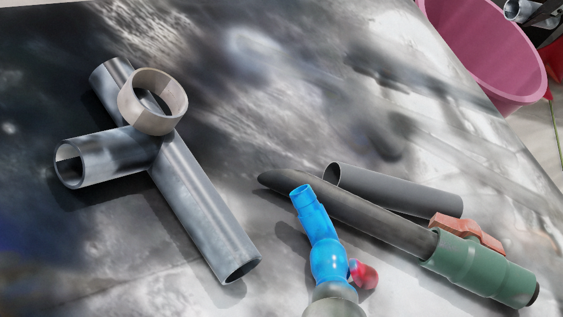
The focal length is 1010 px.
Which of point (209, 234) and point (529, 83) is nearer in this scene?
point (209, 234)

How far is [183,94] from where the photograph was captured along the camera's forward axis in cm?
68.4

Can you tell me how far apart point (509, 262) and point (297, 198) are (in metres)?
0.196

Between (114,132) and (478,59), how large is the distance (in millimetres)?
725

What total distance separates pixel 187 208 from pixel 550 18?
581 millimetres

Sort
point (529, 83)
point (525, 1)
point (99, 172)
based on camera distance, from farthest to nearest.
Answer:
point (529, 83), point (525, 1), point (99, 172)

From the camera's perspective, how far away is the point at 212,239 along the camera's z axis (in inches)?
25.76

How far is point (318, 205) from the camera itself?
723 mm

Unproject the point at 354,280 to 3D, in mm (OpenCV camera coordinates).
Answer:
(51, 86, 709)

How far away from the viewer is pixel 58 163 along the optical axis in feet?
2.125

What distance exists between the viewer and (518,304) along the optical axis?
798mm

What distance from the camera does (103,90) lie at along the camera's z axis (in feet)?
2.276

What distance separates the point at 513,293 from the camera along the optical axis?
31.16 inches

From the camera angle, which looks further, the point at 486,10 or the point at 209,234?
the point at 486,10

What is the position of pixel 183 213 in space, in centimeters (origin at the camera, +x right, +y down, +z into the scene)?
(-6.4, 3.6, 66.5)

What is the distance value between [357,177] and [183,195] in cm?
16.7

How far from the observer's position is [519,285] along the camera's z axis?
2.595ft
